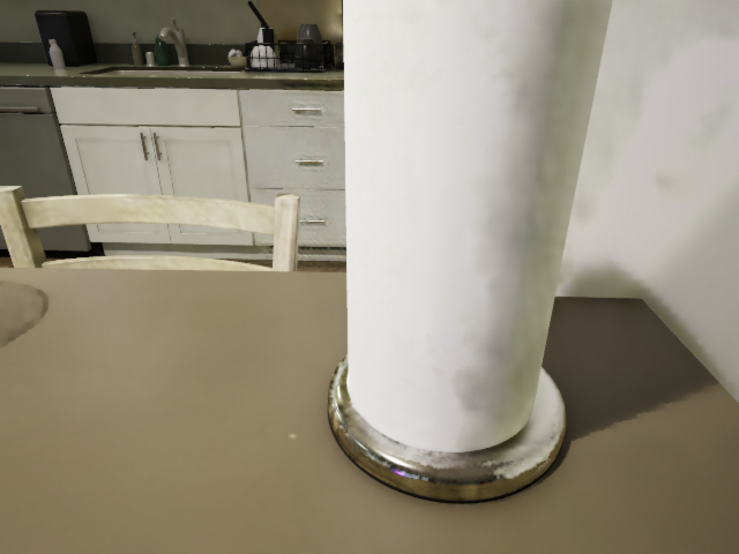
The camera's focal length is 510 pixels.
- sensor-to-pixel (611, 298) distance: 56.1cm.
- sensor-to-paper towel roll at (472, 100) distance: 23.2cm.
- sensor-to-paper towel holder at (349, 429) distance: 35.3cm.
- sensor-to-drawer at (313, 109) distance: 227.3cm.
